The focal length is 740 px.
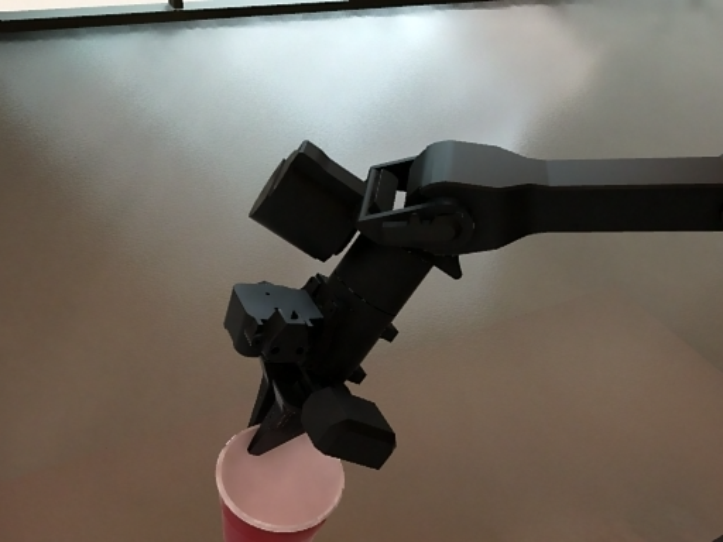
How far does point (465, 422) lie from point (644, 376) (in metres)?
0.578

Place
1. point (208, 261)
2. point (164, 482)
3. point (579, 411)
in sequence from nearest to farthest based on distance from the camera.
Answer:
1. point (164, 482)
2. point (579, 411)
3. point (208, 261)

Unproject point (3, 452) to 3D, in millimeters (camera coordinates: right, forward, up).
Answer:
(-782, 1608, -396)

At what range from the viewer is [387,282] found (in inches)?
20.04

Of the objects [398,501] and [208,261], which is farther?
[208,261]

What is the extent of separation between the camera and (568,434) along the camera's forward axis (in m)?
1.844

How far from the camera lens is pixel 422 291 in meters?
2.236

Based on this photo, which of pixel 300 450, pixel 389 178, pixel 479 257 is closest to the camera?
pixel 389 178

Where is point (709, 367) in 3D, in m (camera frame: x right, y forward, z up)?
(0.998, 2.110, -0.277)

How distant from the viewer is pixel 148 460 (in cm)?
163.5

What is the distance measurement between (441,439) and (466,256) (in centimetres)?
79.4

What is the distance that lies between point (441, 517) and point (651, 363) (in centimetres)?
85.9

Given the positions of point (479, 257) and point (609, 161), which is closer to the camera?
point (609, 161)

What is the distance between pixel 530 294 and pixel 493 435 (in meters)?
0.614

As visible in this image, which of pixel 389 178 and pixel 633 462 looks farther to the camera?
pixel 633 462

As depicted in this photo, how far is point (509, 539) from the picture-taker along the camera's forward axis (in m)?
1.582

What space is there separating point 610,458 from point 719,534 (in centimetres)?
27.8

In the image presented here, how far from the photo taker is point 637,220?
1.532ft

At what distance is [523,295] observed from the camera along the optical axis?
7.473 feet

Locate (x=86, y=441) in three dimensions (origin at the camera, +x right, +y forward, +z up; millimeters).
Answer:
(-618, 1657, -383)

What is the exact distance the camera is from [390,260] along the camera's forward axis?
50.5cm

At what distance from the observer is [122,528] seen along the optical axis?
149.7 cm

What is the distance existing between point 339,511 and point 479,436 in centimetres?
41.4
